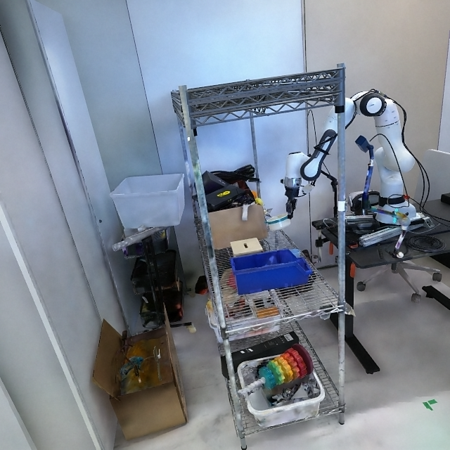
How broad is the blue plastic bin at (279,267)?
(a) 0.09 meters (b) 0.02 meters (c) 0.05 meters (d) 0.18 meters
(d) 0.18 meters
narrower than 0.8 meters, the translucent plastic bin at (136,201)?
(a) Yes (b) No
(a) Yes
